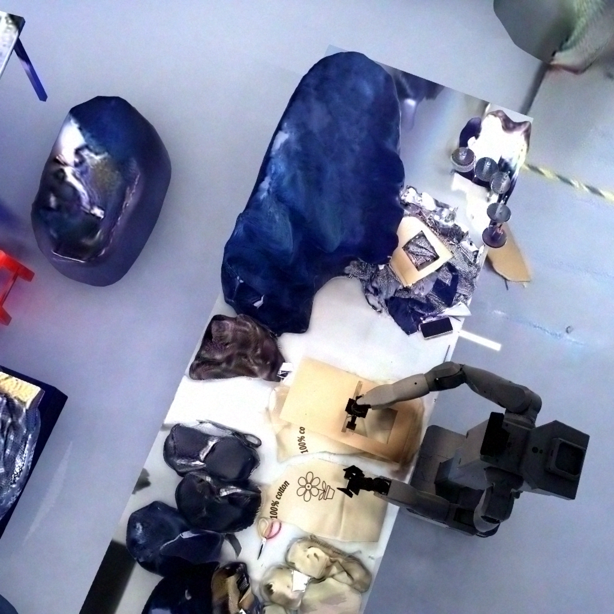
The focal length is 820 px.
What's the camera depth reading for the dark navy bundles at pixel column 238, row 461? Measure in m.
Answer:
Approximately 3.81 meters
camera to the spot at pixel column 9, row 399 distance pls
Measure in m.
Answer:
Approximately 4.21 meters
The spot at pixel column 246, row 606 is how far from the camera? Measure in m.
Answer:
Approximately 3.68 meters
distance from the dark navy bundles at pixel column 238, row 461 to the spot at pixel column 310, row 360? Measure in m.
Answer:
Approximately 0.60 meters
Estimate the camera's range to the spot at pixel column 361, row 538. Measure in m.
Answer:
Approximately 3.87 meters
